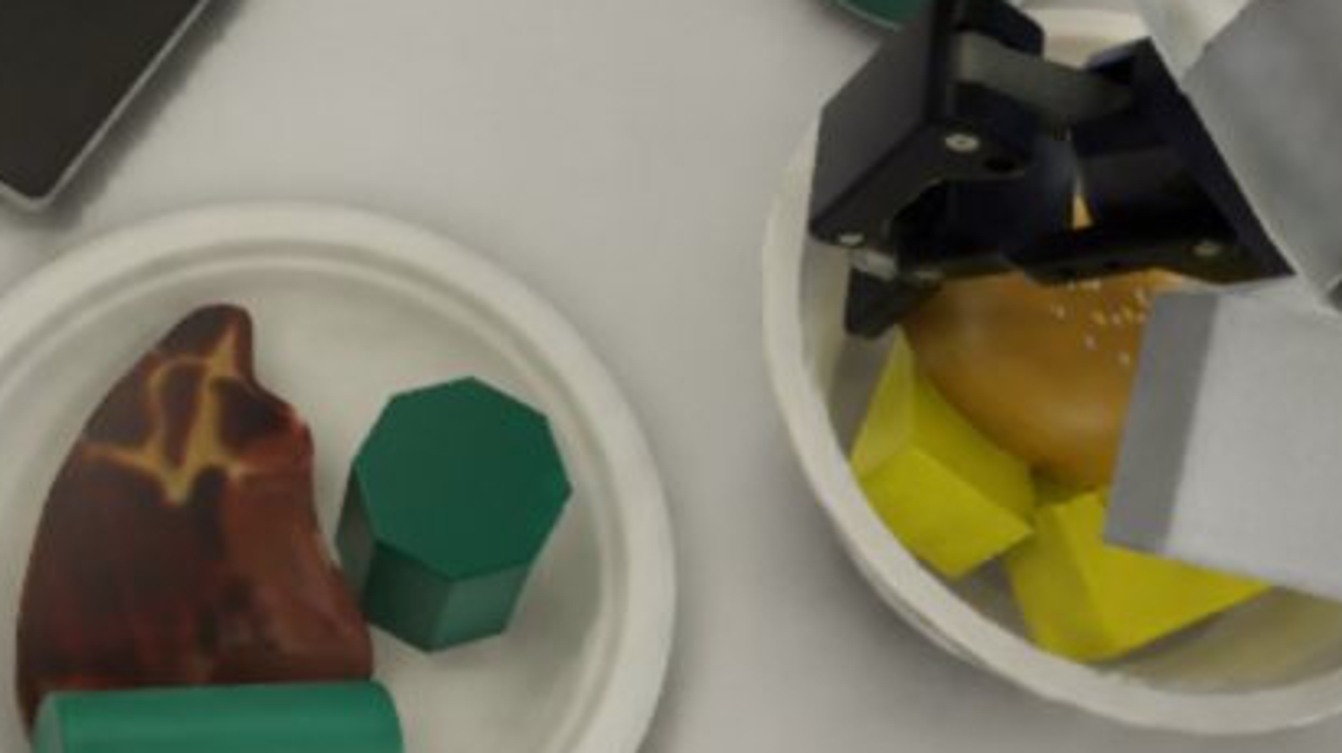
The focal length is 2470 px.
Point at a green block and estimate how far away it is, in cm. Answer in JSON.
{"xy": [407, 528], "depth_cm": 44.5}
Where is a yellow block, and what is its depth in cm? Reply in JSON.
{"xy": [963, 482], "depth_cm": 47.1}
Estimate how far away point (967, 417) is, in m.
0.492
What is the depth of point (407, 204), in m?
0.527
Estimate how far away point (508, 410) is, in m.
0.460
